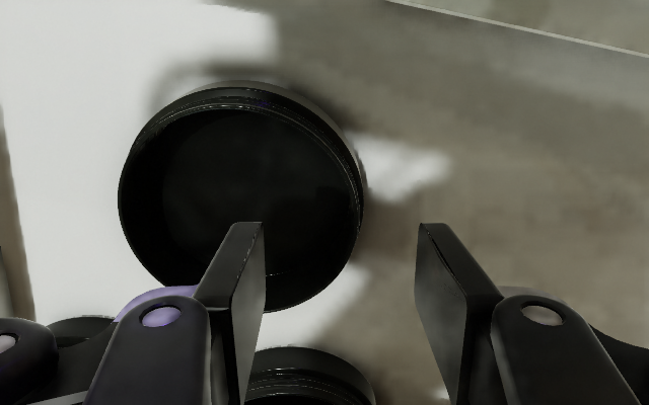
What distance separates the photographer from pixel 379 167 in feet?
0.574

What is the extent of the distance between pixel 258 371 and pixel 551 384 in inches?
7.42

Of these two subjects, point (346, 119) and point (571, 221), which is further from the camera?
point (571, 221)

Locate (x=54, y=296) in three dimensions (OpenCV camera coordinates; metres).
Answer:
(-0.137, 0.048, 0.207)

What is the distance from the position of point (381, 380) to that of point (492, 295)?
0.191m

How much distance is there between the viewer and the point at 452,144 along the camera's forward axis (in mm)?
170

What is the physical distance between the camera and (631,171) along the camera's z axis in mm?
175

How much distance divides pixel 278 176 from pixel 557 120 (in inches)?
4.56

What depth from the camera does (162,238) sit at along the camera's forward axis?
0.593 ft

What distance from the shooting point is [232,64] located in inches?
6.14

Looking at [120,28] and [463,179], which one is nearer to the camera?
[120,28]

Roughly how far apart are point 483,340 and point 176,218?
15.1 centimetres

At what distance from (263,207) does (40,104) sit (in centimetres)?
9.7

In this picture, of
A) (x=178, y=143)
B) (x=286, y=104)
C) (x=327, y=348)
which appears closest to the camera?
(x=286, y=104)

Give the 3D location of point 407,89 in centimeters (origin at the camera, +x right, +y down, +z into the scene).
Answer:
(3.2, -4.4, 16.0)

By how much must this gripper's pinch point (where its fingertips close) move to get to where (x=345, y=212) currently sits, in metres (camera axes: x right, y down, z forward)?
(0.005, -0.009, 0.078)

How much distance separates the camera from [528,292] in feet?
0.231

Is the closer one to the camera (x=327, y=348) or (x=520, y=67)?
(x=520, y=67)

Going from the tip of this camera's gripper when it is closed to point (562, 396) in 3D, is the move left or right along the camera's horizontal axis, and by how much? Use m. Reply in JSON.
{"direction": "right", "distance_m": 0.020}

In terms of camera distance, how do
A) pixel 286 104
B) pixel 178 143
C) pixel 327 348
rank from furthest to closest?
pixel 327 348 → pixel 178 143 → pixel 286 104

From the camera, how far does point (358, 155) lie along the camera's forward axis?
17.2 centimetres

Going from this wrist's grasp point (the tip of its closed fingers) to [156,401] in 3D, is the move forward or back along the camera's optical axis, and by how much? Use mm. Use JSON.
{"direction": "back", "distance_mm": 63}

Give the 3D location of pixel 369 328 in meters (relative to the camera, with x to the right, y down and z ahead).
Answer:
(0.024, 0.067, 0.216)

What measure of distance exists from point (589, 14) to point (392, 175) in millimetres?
91

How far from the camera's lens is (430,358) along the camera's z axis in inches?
8.91

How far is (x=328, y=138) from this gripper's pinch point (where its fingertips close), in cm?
5.8

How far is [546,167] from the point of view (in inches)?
6.87
